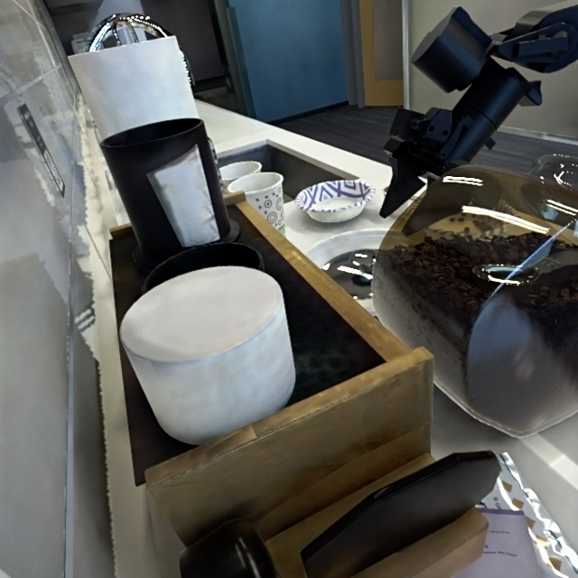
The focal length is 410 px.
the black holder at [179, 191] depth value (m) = 0.26
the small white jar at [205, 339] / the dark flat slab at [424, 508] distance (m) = 0.10
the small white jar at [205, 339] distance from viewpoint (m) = 0.14
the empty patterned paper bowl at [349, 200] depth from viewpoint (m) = 0.81
